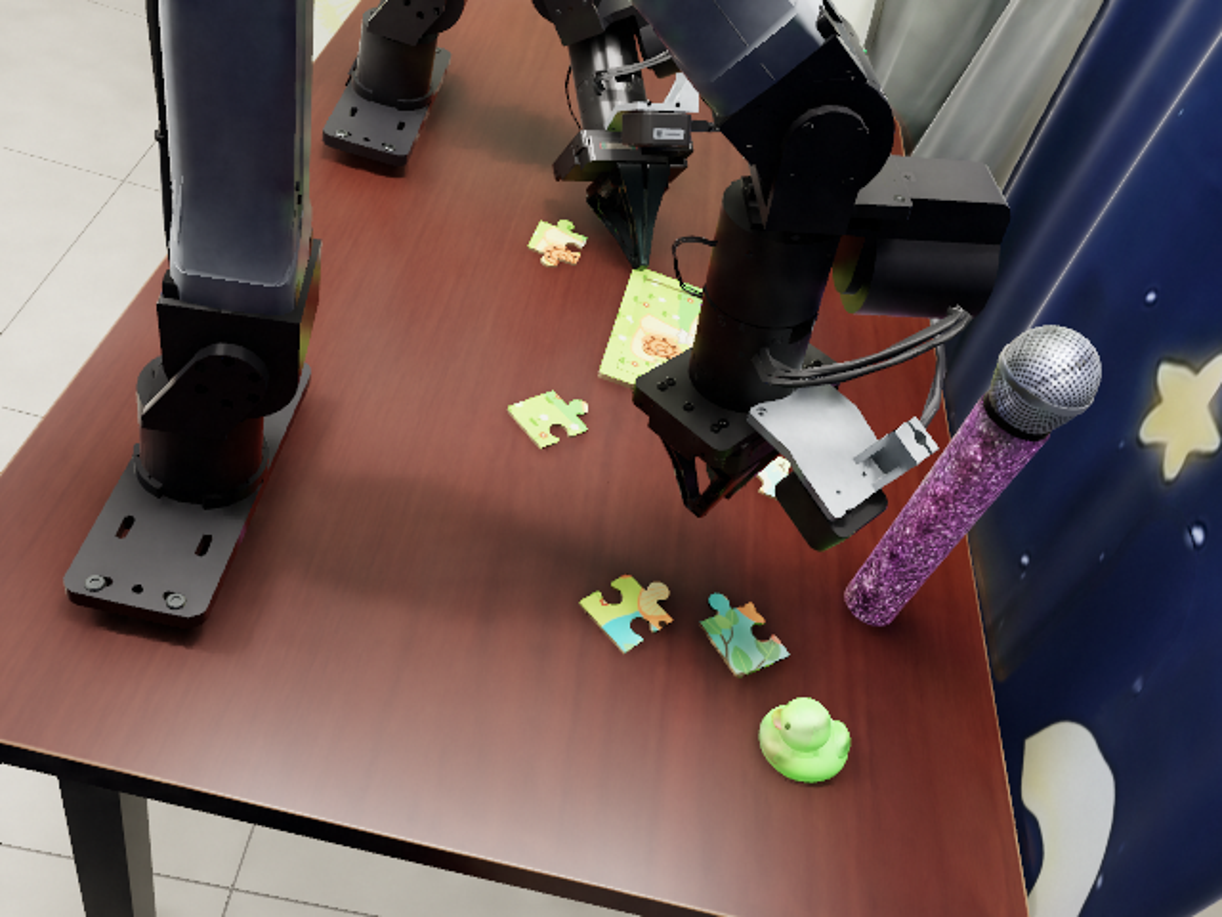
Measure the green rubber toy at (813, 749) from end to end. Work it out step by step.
True span ~ 4.9 cm
Opposite edges: (770, 710), (838, 772)
Apparent span = sqrt((838 - 770)**2 + (772 - 710)**2) = 92 px
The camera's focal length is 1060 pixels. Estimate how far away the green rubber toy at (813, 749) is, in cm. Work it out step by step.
Depth = focal length * true span / apparent span = 1060 * 4.9 / 92 = 56.5 cm
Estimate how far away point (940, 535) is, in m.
0.60
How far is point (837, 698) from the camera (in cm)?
62.6
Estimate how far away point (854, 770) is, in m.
0.59
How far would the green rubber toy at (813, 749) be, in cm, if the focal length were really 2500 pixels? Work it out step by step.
Depth = focal length * true span / apparent span = 2500 * 4.9 / 92 = 133.2 cm
